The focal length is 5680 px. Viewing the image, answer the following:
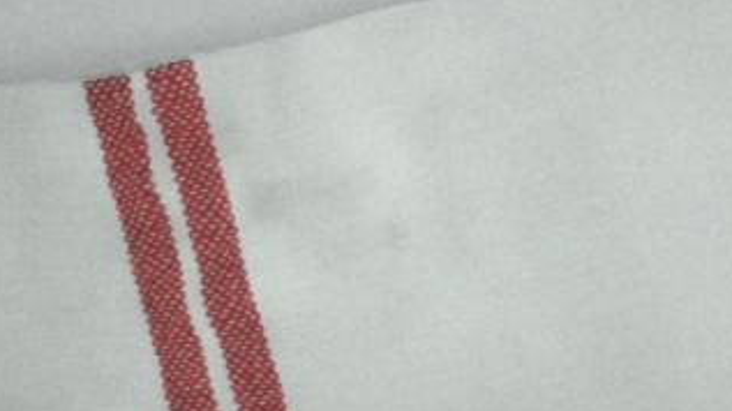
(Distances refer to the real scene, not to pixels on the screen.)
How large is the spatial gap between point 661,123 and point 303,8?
0.09 m

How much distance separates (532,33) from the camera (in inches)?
50.24

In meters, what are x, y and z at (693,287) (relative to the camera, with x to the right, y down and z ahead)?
(0.071, 0.018, 1.237)

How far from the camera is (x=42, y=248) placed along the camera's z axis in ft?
4.08

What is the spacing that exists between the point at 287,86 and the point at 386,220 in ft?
0.14

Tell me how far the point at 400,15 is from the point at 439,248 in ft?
0.20

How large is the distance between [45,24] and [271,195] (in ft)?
0.26

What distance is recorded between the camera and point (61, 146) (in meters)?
1.26

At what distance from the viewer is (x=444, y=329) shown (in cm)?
123.7

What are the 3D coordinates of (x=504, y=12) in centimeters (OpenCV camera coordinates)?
(3.1, -4.4, 128.1)

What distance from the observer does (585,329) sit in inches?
48.62

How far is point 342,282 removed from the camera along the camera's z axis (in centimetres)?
124.3

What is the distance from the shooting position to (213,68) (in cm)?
127.3

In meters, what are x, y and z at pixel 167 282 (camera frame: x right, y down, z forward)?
(-0.043, 0.017, 1.245)

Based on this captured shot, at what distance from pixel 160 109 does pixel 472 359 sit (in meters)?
0.09

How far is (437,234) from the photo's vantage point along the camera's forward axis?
125.0 centimetres

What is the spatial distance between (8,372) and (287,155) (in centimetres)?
8.5

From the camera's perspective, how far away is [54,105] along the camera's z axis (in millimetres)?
1262
